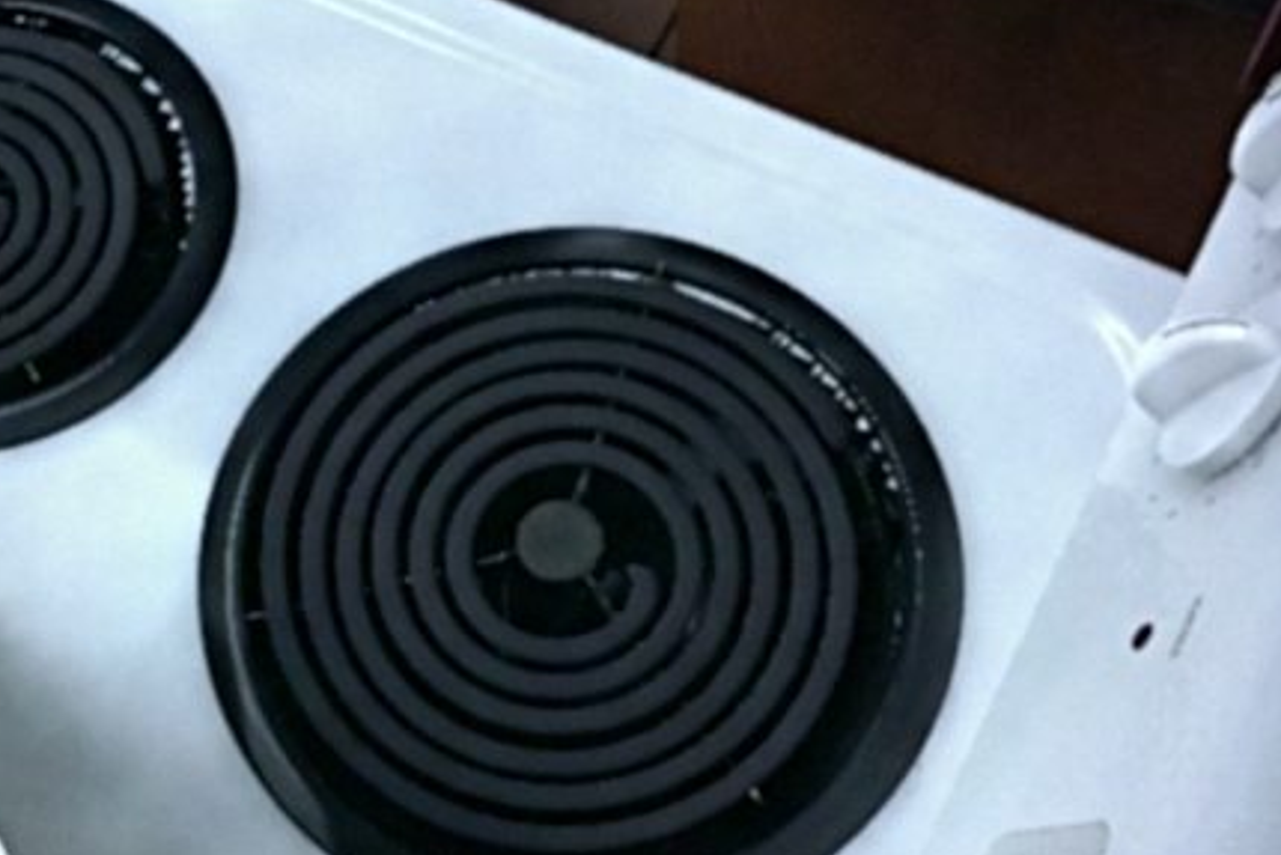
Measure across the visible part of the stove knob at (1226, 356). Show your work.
Actual size ≈ 3.0 cm
Edges: (1207, 316), (1263, 432)
Size in pixels = √((1263 - 1207)² + (432 - 316)²) = 129 px
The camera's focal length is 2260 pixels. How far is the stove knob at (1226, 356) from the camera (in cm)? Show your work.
Distance from the camera = focal length · actual size / size in pixels = 2260 · 3.0 / 129 = 52.6 cm
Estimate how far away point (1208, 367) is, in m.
0.535
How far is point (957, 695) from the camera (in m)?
0.714
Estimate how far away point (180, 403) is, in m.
0.775
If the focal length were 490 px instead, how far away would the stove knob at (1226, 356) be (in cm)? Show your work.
Distance from the camera = focal length · actual size / size in pixels = 490 · 3.0 / 129 = 11.4 cm
